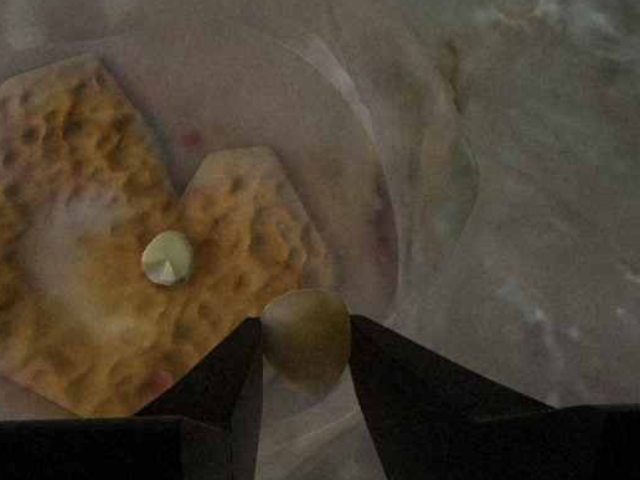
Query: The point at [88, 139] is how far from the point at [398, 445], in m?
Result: 0.171 m.
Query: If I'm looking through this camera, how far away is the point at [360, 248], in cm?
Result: 18.6 cm.
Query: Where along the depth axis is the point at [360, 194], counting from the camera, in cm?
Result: 19.1 cm.
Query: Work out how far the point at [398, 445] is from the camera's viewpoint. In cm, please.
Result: 8.1 cm.
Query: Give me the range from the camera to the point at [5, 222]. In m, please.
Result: 0.159 m.
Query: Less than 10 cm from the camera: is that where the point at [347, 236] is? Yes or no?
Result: No.
